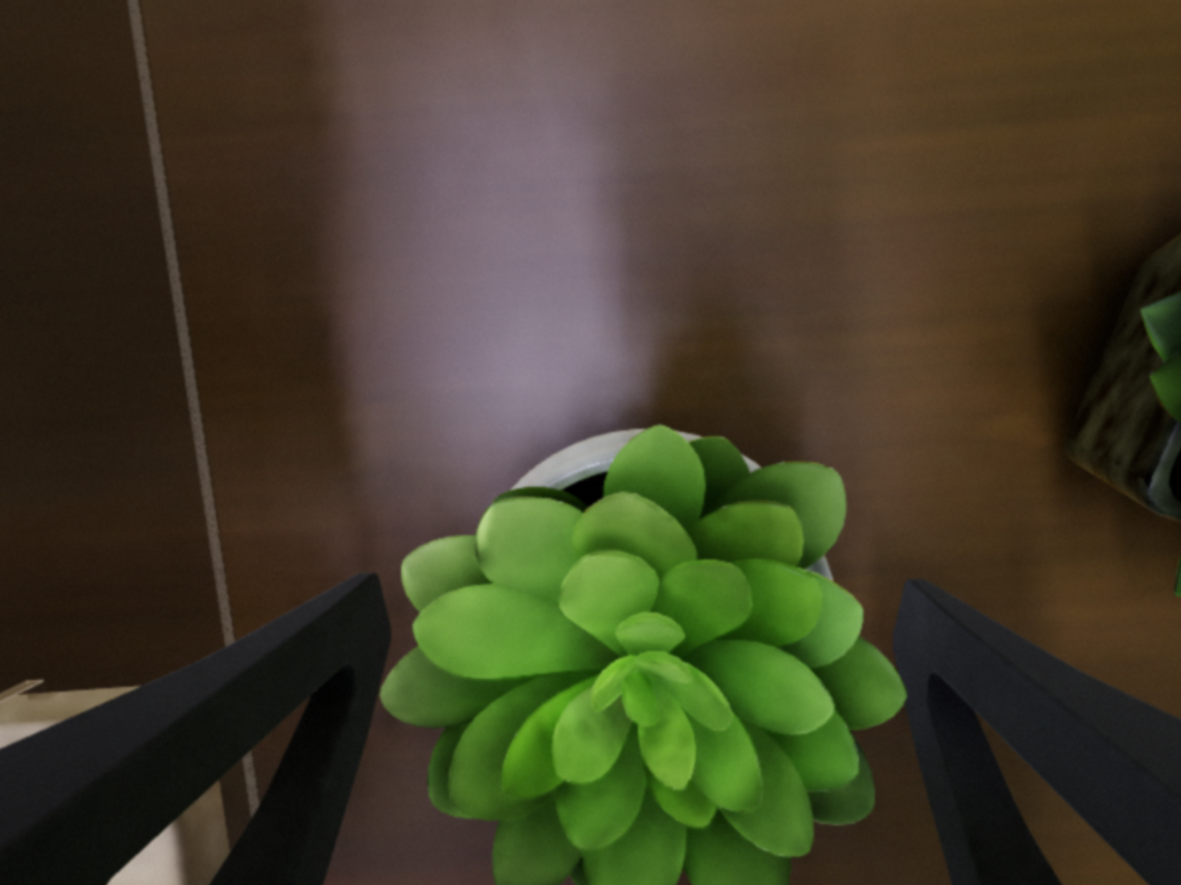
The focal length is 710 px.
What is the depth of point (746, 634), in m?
0.096
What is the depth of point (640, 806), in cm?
9.8
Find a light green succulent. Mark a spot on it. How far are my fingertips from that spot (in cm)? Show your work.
Where the fingertips would meet: at (639, 605), depth ≈ 11.8 cm
Light green succulent: at (685, 684), depth ≈ 9.0 cm
Ahead = object depth - fingertip depth = 9.0 - 11.8 = -2.8 cm
Right of the fingertips ≈ 0.5 cm
Down from the fingertips ≈ 0.4 cm
Distance = √(ahead² + right² + down²) = √((-2.8)² + 0.5² + 0.4²) = 2.9 cm
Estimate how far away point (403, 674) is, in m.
0.094
